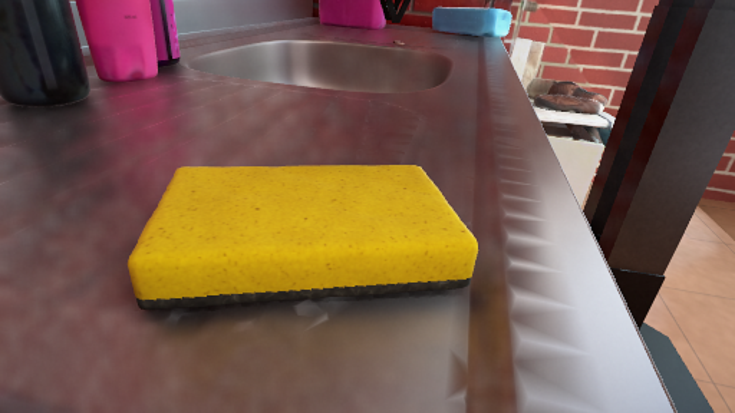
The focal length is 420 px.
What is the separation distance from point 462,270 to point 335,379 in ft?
0.188

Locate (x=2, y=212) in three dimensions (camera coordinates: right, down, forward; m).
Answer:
(-0.155, 0.003, 0.177)

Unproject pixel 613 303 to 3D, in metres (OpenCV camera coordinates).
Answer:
(0.082, 0.032, 0.139)

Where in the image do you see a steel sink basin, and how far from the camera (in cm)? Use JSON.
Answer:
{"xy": [320, 60], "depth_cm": 80.9}

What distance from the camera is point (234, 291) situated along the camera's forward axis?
0.132 meters

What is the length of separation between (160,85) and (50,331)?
12.89 inches

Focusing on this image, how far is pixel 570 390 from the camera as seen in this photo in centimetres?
10.7

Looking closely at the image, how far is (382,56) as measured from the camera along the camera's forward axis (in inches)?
30.96

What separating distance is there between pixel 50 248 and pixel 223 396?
0.330ft

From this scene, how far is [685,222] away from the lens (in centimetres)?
53.7

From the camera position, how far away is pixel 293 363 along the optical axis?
0.120 meters

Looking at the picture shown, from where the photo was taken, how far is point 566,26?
2.092m

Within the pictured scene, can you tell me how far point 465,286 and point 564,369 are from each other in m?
0.044

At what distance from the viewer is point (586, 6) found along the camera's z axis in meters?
2.035

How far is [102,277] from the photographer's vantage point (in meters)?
0.145

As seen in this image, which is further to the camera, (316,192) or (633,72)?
(633,72)

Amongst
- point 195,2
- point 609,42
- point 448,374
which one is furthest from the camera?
point 609,42

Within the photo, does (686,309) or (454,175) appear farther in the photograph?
(686,309)
